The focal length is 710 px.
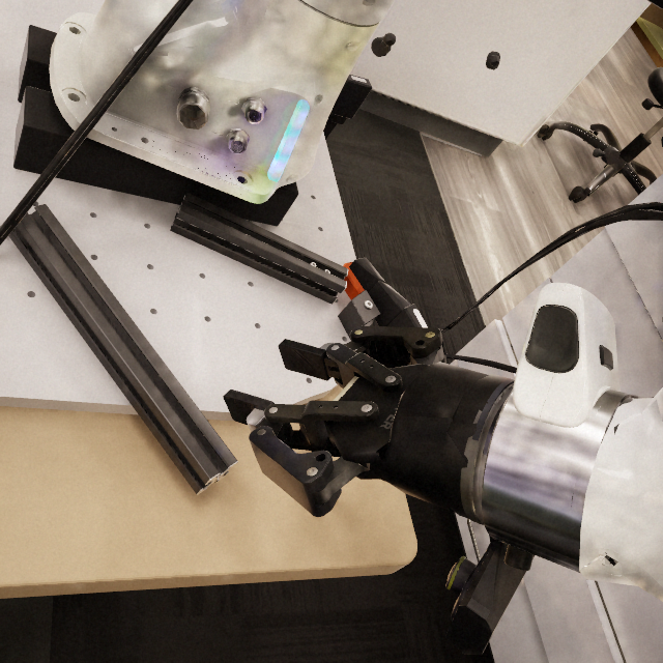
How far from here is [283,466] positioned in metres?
0.369

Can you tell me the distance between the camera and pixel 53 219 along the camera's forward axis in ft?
1.606

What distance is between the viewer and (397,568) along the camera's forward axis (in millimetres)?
522

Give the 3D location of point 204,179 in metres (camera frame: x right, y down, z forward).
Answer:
(-0.095, -0.114, 0.531)

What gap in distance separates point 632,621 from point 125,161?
98.7cm

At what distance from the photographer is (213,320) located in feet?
1.781

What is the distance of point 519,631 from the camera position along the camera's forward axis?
1.258 metres

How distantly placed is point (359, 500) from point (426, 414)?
0.661 feet

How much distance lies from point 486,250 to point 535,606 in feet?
4.319

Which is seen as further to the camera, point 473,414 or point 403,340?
point 403,340

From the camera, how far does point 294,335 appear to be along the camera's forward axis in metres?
0.576

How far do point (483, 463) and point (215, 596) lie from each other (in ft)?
3.337

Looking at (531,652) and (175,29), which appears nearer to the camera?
(175,29)

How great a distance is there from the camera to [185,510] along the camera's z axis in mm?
458

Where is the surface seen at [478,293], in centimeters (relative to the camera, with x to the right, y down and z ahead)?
(44.2, -11.4, 213.7)

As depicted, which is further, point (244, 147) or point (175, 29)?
point (244, 147)

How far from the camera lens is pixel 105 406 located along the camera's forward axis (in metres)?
0.462
